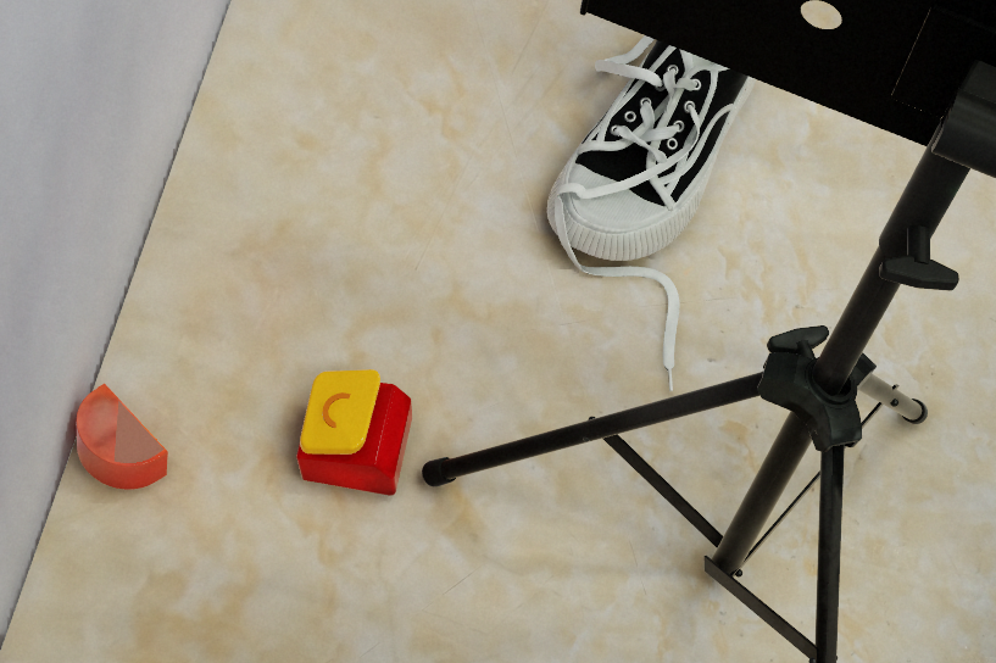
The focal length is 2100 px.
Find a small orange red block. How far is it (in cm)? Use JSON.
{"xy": [106, 440], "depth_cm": 133.7}
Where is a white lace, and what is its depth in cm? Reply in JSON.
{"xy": [635, 179], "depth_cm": 149.8}
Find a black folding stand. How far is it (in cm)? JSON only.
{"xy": [941, 33], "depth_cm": 97.2}
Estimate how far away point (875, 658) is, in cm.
140.9
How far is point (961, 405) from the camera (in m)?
1.516
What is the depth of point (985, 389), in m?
1.527
